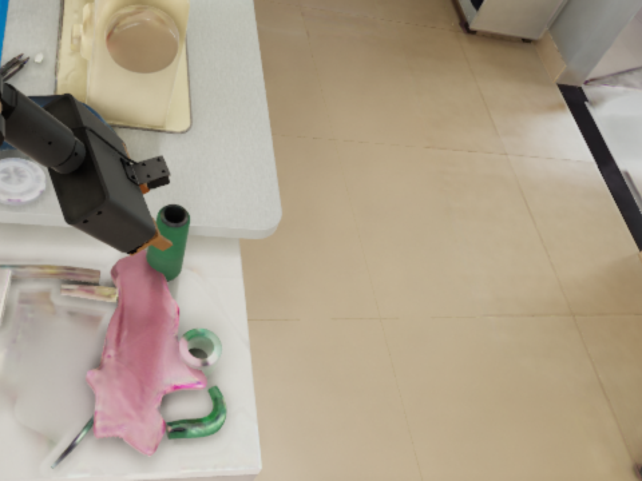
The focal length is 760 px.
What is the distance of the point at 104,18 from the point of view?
899mm

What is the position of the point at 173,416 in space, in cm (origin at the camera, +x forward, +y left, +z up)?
(86.4, 16.6, -19.7)

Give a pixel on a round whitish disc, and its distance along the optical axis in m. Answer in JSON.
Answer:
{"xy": [24, 185], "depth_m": 0.926}

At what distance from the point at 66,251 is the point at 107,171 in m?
0.252

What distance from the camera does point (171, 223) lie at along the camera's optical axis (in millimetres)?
882

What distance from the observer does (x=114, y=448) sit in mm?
824

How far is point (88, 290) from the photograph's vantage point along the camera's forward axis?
909mm

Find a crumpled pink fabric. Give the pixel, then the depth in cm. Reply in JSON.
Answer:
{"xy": [123, 408], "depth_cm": 82.6}

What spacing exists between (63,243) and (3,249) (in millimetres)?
67

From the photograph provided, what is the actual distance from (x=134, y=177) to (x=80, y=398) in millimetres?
256

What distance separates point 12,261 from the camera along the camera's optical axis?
91.8 centimetres

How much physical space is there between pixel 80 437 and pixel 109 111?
43.1 cm

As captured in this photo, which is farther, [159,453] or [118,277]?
[118,277]

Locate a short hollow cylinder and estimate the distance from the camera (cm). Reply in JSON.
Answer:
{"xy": [206, 364], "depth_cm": 87.8}

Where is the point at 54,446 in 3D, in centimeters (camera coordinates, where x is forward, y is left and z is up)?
(80.7, 27.7, -21.5)

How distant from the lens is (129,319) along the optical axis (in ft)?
2.920

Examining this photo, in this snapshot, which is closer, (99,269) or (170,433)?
(170,433)

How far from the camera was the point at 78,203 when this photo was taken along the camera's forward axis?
711 mm

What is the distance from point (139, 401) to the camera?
2.745ft

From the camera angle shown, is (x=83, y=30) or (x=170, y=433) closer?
(x=170, y=433)
